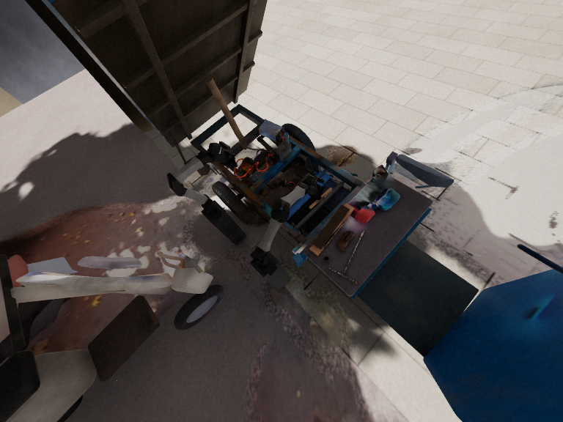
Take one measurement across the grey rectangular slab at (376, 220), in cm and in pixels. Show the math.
True span ~ 72.6 cm
Opposite edges: (326, 274), (408, 186)
Apparent span = sqrt((408 - 326)**2 + (274 - 186)**2) = 120 px
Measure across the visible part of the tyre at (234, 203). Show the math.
True span ~ 47.2 cm
Opposite edges: (214, 182), (251, 221)
Apparent span = sqrt((251 - 214)**2 + (221 - 182)**2) = 54 px
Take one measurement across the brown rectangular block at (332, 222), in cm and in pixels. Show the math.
True span ~ 30.2 cm
Opposite edges: (316, 246), (345, 206)
Apparent span = sqrt((345 - 316)**2 + (246 - 206)**2) = 49 px
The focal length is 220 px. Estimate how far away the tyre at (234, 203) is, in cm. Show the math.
Distance from the camera = focal length * true span / apparent span = 220 * 47.2 / 54 = 192.3 cm
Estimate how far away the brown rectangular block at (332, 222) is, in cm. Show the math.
Distance from the camera = focal length * true span / apparent span = 220 * 30.2 / 49 = 135.6 cm
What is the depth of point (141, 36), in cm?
80.5
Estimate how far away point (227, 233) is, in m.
1.875
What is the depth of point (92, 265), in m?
1.234
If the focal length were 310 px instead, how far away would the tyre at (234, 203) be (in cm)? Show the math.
Distance from the camera = focal length * true span / apparent span = 310 * 47.2 / 54 = 271.0 cm
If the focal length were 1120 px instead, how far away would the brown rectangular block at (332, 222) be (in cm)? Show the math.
Distance from the camera = focal length * true span / apparent span = 1120 * 30.2 / 49 = 690.3 cm
